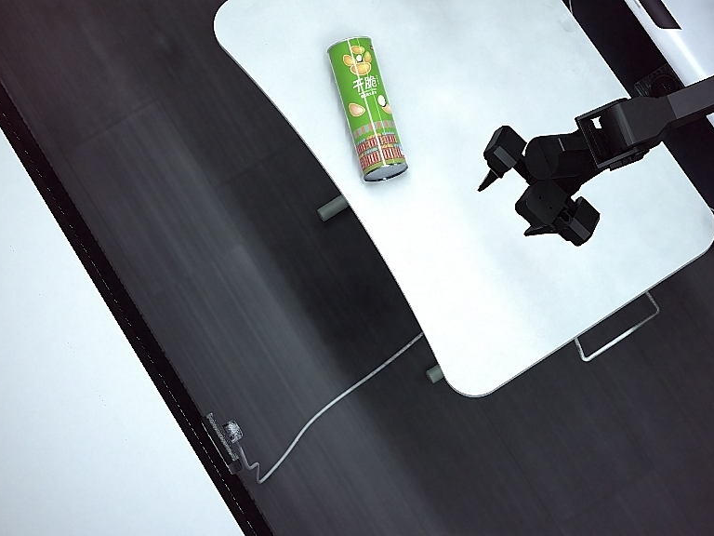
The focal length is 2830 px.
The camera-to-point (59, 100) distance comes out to 4.9 metres.
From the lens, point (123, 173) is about 4.9 metres away.
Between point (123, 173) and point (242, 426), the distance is 0.5 metres.
